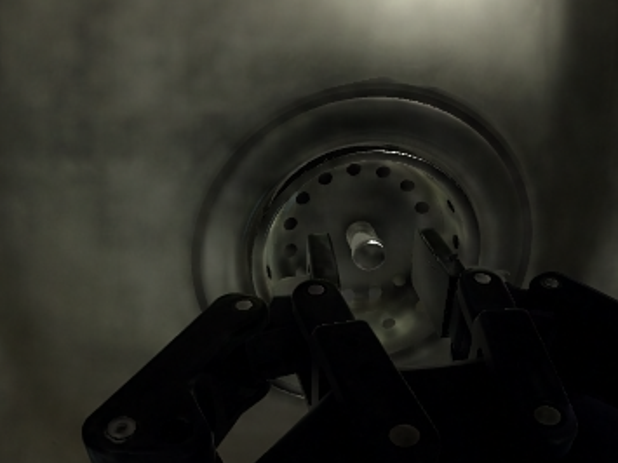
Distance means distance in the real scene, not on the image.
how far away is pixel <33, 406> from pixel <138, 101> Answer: around 139 mm
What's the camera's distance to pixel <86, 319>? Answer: around 168 mm
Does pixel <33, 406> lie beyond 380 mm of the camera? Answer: no
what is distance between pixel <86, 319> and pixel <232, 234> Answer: around 64 mm
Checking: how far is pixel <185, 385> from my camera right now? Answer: around 92 mm
